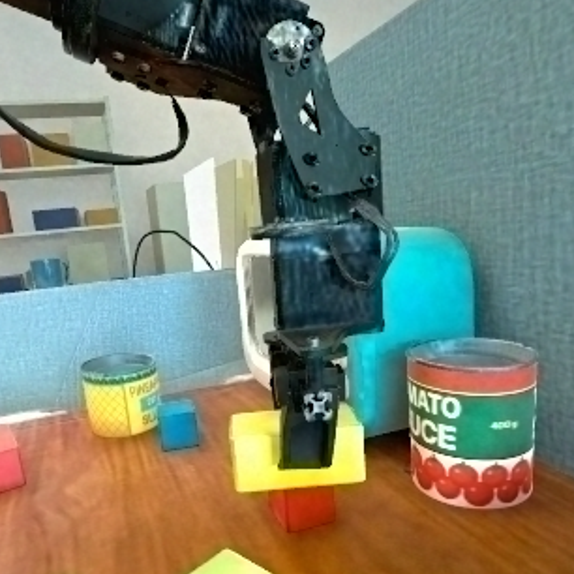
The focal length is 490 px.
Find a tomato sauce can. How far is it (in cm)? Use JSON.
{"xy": [451, 392], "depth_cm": 26.1}
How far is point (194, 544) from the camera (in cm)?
26.3
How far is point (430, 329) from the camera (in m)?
0.326
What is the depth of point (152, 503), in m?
0.308
